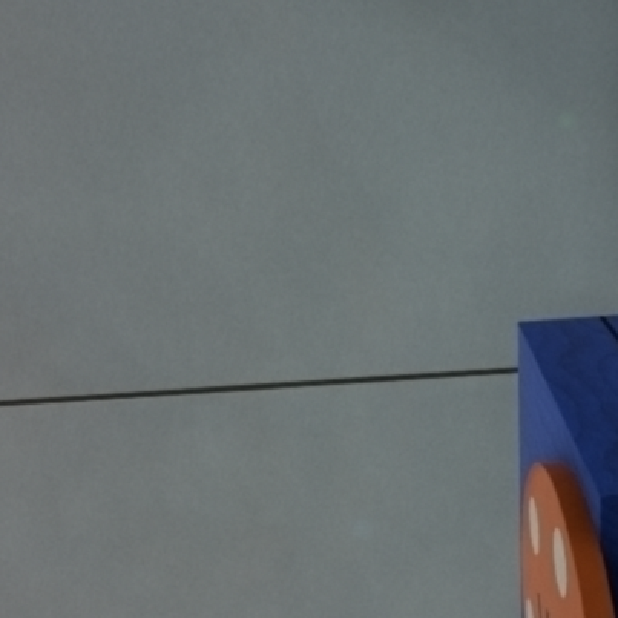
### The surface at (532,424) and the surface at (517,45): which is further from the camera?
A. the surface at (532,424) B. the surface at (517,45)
B.

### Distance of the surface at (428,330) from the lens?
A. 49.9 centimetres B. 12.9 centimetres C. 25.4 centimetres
A.

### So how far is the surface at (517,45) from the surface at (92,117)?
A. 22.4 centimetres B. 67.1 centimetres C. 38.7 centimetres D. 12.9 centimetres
A.

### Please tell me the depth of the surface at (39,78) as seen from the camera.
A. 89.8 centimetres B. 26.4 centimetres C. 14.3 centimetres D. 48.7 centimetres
D.

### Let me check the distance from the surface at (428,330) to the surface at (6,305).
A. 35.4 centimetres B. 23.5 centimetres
B.

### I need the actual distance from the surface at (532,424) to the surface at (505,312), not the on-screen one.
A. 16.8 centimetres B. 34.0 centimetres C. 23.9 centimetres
C.

